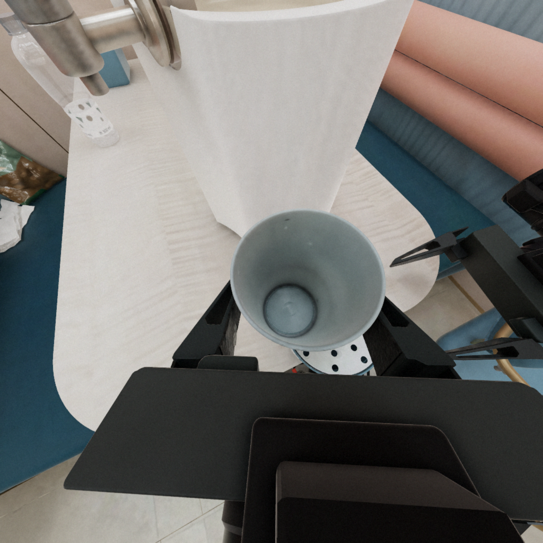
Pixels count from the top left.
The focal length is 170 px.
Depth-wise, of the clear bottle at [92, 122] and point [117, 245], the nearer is point [117, 245].
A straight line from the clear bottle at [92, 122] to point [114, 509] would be 1352 millimeters long.
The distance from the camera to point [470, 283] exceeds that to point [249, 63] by 856 millimeters.
